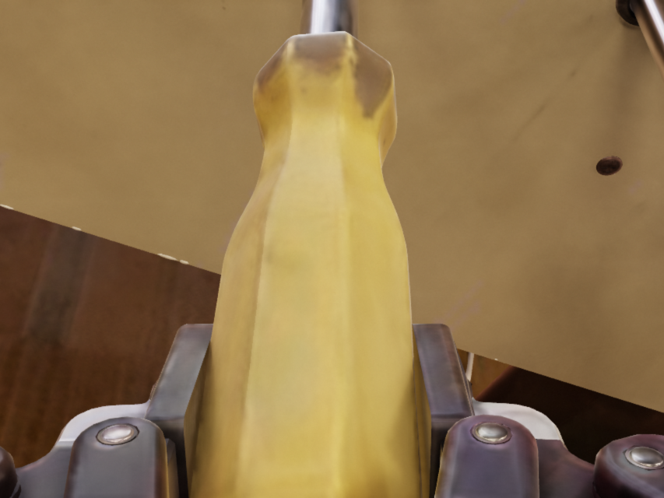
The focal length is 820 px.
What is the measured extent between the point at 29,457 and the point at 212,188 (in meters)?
0.65

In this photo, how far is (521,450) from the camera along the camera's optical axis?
0.338ft

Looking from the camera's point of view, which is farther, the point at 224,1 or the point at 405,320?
the point at 224,1

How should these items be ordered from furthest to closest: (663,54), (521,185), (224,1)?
(521,185), (224,1), (663,54)

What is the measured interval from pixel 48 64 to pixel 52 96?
18 mm

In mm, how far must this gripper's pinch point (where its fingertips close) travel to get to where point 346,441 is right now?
41

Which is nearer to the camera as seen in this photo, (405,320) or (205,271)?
(405,320)

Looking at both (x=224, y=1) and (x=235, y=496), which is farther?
(x=224, y=1)

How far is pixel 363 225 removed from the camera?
5.78 inches

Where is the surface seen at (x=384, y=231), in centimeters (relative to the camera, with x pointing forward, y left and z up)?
(15.0, -1.0, 0.3)

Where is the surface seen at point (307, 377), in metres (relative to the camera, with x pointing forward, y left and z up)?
(0.122, 0.004, -0.019)

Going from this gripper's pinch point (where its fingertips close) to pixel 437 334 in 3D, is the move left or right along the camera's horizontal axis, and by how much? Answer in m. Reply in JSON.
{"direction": "right", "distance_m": 0.022}

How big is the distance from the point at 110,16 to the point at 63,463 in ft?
0.96

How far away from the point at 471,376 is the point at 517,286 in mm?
884

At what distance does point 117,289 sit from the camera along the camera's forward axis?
3.777ft

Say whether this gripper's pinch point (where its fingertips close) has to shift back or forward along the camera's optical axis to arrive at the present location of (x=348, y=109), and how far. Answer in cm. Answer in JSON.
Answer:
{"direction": "forward", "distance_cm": 2.0}

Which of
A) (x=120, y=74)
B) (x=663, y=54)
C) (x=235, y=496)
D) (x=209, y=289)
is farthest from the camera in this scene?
(x=209, y=289)

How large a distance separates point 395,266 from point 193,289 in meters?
1.09

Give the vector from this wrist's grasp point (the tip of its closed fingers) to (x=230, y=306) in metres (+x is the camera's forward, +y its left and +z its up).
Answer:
(-0.013, 0.014, 0.012)

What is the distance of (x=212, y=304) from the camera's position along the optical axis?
120.8cm

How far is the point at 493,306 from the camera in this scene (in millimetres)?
511

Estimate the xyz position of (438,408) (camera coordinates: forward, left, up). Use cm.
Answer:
(11.8, -1.5, -2.3)

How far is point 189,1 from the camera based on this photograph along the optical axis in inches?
14.13

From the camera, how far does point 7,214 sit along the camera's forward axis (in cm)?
114.8

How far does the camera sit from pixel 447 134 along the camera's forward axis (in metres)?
0.41

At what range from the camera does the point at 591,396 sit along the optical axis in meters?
0.64

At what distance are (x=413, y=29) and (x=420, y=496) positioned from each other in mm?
283
